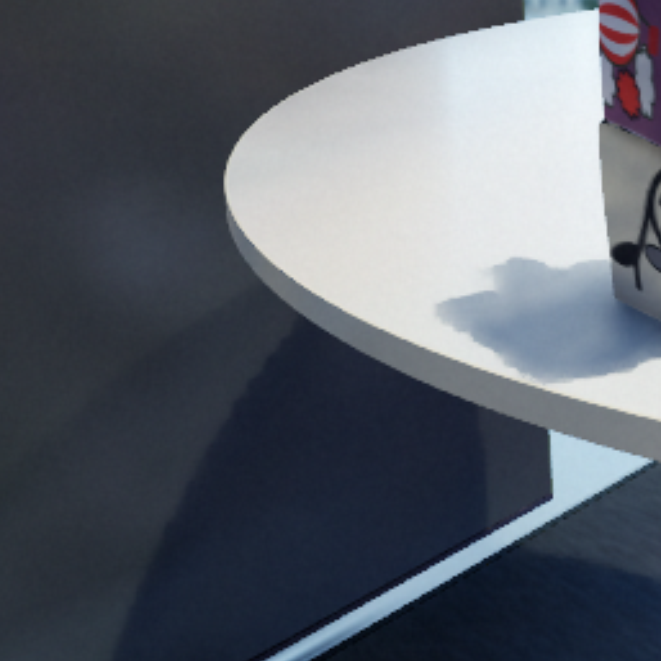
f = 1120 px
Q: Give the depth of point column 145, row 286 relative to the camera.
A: About 116.2 centimetres
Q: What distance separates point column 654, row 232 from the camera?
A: About 43.0 centimetres
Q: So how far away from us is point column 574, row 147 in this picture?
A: About 68.9 centimetres
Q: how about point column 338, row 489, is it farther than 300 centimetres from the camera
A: No
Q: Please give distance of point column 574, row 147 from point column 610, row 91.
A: About 26.8 centimetres
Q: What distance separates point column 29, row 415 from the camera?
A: About 113.9 centimetres
